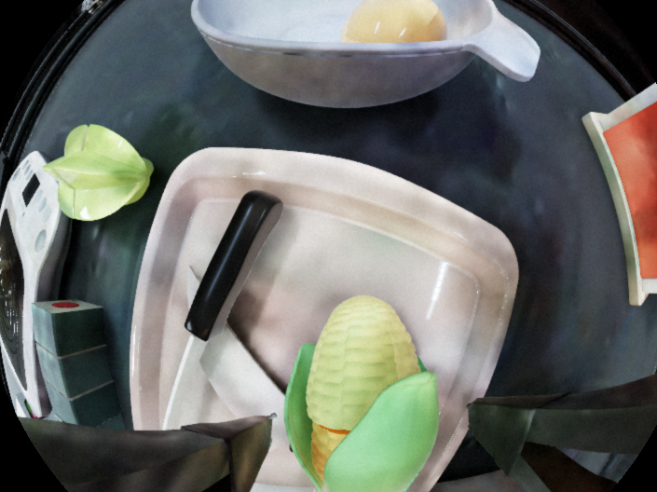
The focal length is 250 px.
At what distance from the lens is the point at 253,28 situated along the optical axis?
0.091 m

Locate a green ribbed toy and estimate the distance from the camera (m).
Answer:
(68, 190), 0.075 m

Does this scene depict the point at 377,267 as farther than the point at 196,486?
Yes

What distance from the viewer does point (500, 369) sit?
0.086 meters

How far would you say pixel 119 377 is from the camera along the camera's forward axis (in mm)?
92

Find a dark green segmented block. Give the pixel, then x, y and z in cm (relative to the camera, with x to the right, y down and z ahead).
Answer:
[79, 363], at (-12.7, 5.7, 7.0)

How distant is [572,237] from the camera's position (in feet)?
0.297

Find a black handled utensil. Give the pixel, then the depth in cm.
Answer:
(252, 217), 7.5 cm

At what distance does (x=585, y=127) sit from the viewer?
0.095 meters

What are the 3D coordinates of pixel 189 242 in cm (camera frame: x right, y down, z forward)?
(-5.9, -0.2, 9.4)

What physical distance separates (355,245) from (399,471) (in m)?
0.076

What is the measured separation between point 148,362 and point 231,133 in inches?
4.42

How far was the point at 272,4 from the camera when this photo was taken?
0.292 feet

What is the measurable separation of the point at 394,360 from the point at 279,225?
63mm

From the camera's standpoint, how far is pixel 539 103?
0.099 meters

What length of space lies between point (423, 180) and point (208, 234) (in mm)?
92

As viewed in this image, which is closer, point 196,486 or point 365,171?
point 196,486

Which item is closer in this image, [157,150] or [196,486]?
[196,486]

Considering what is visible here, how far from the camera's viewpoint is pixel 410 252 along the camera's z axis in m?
0.091

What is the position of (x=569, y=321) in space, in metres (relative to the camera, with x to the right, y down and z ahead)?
(0.133, 0.041, 0.086)
